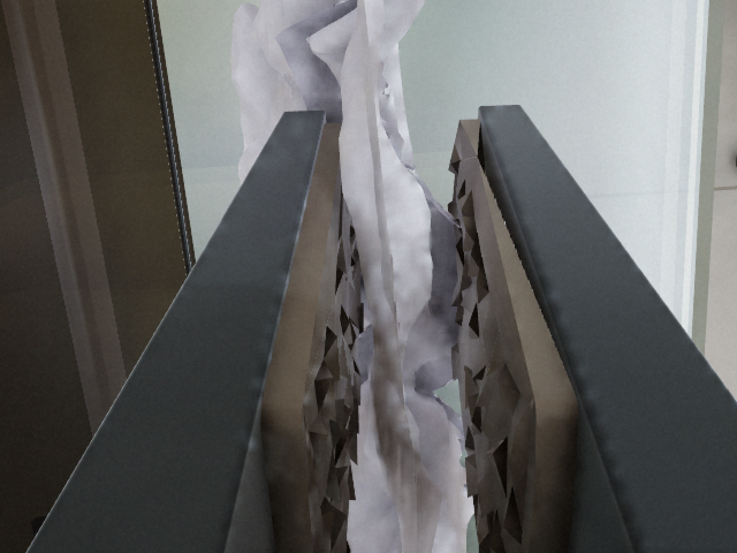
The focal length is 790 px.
Measured from the camera, the closer of pixel (314, 100) and pixel (250, 222) is pixel (250, 222).
Relative to the camera, pixel (400, 118) sits at a depth of 72 mm.
The distance from the camera to pixel (730, 548) comes out to 28 mm.
As for pixel (717, 401) and pixel (350, 260), the farther away is pixel (350, 260).
